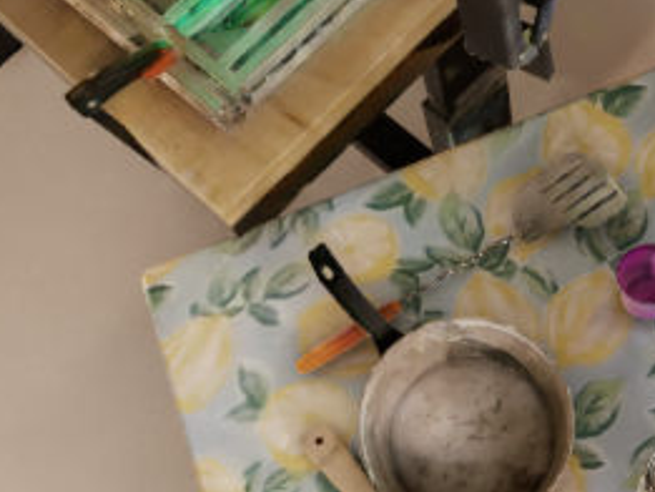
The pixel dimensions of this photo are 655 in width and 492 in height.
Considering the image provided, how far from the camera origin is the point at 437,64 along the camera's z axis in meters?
1.021

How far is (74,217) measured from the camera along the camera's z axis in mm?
1881

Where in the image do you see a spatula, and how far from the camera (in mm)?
[528, 202], 864 mm

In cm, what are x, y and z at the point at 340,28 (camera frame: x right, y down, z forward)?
(1.1, -19.3, 91.4)

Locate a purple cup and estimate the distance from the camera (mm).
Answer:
[643, 287], 826 mm

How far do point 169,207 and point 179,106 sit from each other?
3.090ft

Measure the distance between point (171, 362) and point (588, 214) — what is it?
1.220 ft

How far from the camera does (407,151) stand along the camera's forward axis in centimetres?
157.5

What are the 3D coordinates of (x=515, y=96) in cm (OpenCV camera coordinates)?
(32.9, -26.1, 178.4)

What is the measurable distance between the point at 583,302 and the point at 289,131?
285 millimetres

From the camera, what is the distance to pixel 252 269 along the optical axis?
0.912m

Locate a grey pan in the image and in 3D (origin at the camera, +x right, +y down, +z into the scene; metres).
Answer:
[480, 455], at (0.119, 0.163, 0.803)

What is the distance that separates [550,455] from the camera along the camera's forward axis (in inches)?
31.14

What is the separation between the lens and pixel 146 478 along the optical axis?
5.448ft

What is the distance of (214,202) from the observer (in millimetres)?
873

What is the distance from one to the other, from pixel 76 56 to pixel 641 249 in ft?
1.753

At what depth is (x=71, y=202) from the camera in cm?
189.5
